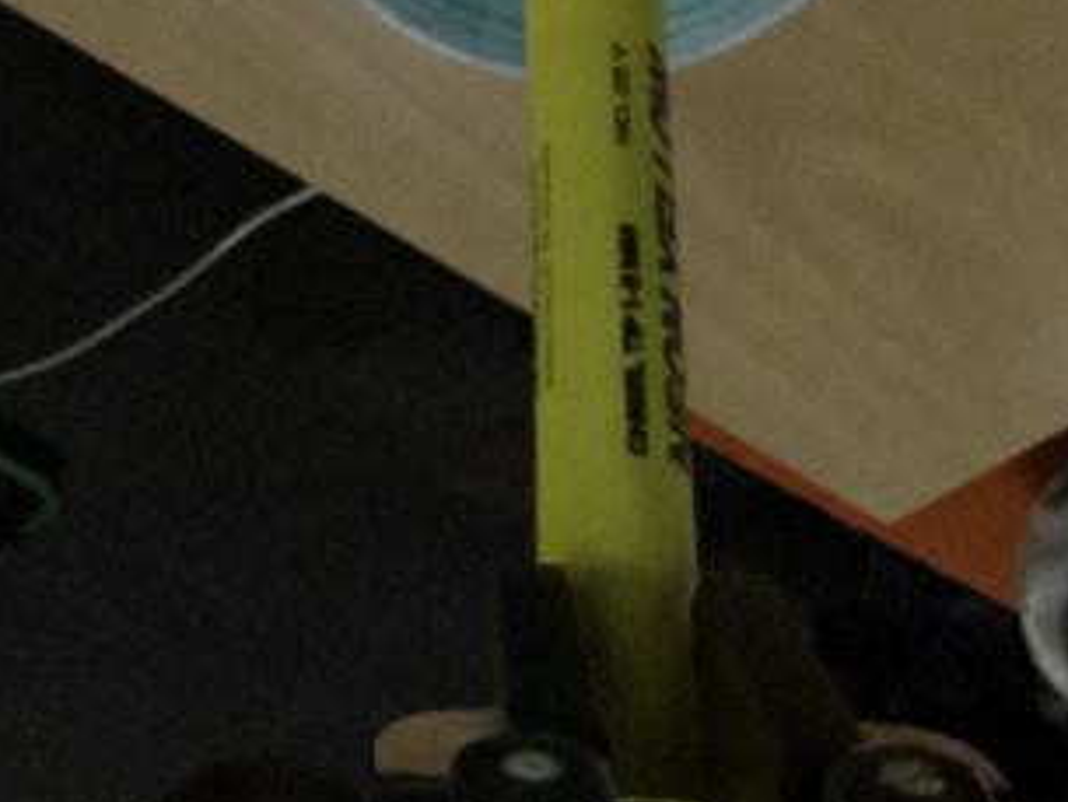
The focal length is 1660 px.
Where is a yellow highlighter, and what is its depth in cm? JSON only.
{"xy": [597, 260], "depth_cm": 18.5}
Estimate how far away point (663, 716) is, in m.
0.16
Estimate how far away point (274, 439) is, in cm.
178.3
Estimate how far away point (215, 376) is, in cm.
170.3
